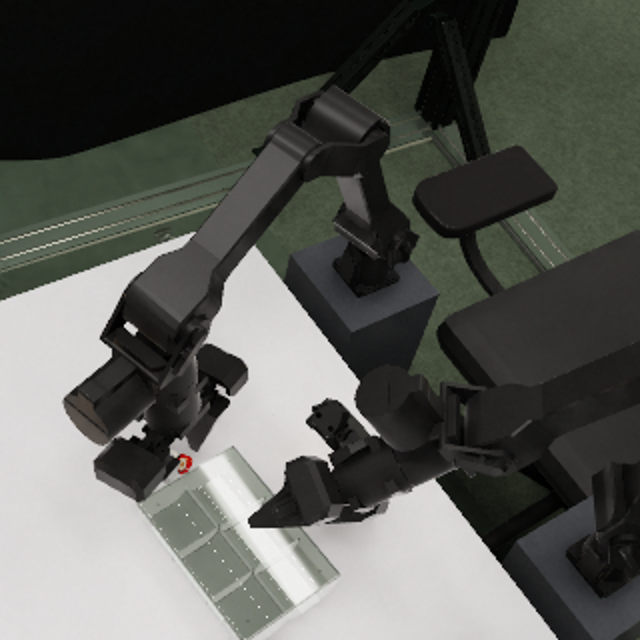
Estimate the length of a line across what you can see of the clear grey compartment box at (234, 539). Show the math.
Real size ~ 18.2 cm
Edges: (185, 474), (294, 617)
Apparent size = sqrt((294 - 185)**2 + (617 - 474)**2) = 180 px
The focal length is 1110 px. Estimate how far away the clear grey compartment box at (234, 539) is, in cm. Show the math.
Depth = focal length * real size / apparent size = 1110 * 18.2 / 180 = 112.2 cm
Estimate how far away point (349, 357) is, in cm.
139.8
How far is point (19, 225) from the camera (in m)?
2.145
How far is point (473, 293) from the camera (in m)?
2.261
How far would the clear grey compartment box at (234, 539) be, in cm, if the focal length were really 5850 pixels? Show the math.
Depth = focal length * real size / apparent size = 5850 * 18.2 / 180 = 591.5 cm
